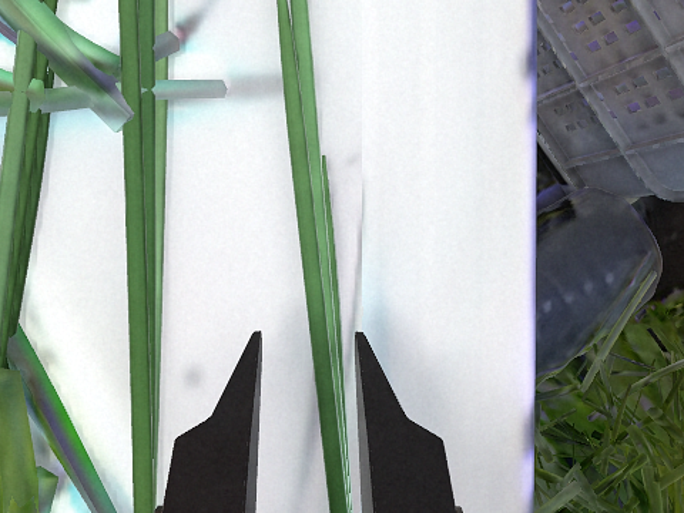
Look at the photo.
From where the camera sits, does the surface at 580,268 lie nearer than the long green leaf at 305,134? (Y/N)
N.
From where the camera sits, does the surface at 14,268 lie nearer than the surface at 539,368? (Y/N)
Y.
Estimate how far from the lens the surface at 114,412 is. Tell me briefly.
6.0 inches.
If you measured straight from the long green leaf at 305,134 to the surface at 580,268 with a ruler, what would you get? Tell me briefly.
Roughly 17.0 inches.
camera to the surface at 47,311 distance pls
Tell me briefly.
The depth is 5.8 inches.
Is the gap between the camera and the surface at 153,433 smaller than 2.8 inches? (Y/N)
N.
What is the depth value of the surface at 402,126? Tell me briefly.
Roughly 6.1 inches.
